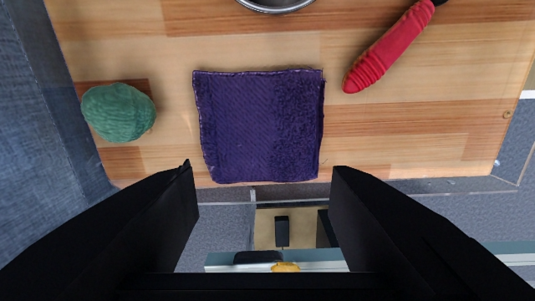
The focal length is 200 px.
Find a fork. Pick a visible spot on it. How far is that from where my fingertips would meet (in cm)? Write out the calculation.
Where the fingertips would meet: pixel (265, 189), depth ~ 7.9 cm
Fork: pixel (374, 59), depth ~ 15.5 cm
Forward = object depth - fingertip depth = 15.5 - 7.9 = 7.6 cm
Right of the fingertips ~ 8.4 cm
Down from the fingertips ~ -8.6 cm
Total distance = sqrt(forward**2 + right**2 + down**2) = sqrt(7.6**2 + 8.4**2 + (-8.6)**2) = 14.2 cm
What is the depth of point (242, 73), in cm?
16.7
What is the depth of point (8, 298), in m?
0.029
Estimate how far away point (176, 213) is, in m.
0.062
